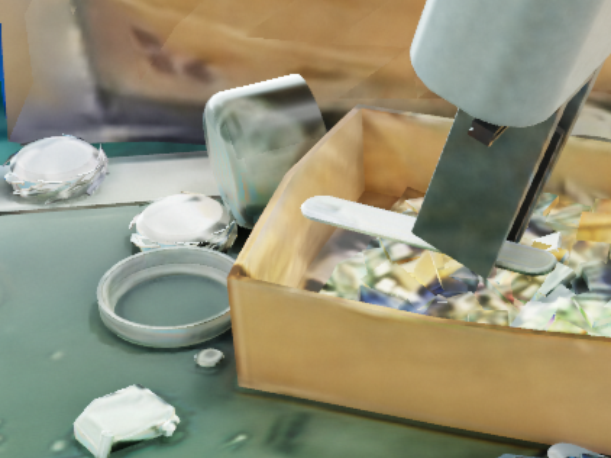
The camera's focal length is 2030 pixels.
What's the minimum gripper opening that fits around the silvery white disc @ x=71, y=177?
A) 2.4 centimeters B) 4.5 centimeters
B
